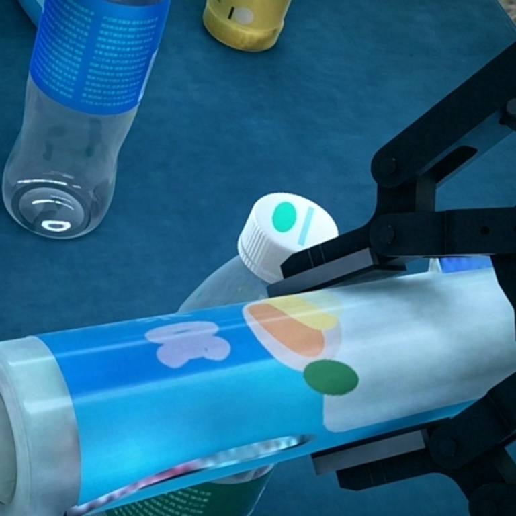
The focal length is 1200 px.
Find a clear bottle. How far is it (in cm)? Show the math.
Position in the image: (87, 58)
Endpoints: (25, 97), (131, 124)
Size in the image = √((131 - 25)² + (124 - 97)²) = 109 px
Real size ≈ 5.9 cm
Depth = focal length × real size / size in the image = 1200 × 5.9 / 109 = 65.0 cm
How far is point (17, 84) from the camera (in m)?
0.80
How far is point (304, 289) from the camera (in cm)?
34.7
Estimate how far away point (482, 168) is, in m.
0.91
